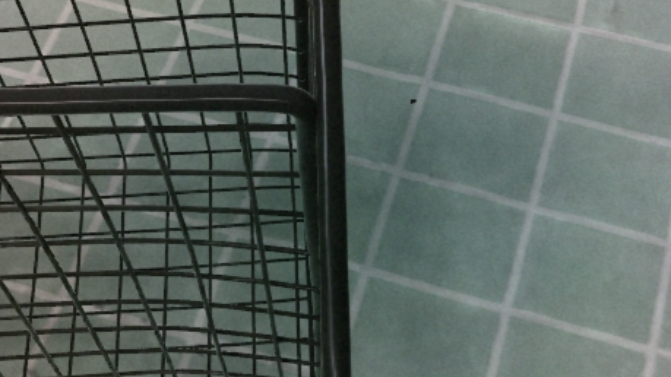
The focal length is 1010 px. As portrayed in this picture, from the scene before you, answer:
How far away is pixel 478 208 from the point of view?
34.5cm

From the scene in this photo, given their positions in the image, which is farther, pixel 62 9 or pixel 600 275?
pixel 62 9

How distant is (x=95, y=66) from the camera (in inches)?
10.48

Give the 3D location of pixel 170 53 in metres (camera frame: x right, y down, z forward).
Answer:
(-0.062, -0.051, 0.378)

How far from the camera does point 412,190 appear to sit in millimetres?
349

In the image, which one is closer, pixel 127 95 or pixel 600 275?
pixel 127 95

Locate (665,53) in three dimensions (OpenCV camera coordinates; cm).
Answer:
(12.2, -5.0, 37.4)

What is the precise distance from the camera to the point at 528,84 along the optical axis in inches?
14.56

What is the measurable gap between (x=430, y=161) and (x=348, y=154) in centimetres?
2.9

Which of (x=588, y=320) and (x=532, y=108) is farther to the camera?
(x=532, y=108)

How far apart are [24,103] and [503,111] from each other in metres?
0.253

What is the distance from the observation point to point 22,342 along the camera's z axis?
323mm

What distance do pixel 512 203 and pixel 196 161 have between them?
11.1 cm

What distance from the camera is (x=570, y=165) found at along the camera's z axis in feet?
1.158

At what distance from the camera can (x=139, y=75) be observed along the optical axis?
14.71 inches

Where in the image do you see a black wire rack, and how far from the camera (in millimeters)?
[313,107], 135 millimeters

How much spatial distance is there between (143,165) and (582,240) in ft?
0.504

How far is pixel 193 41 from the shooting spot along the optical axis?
38.1cm
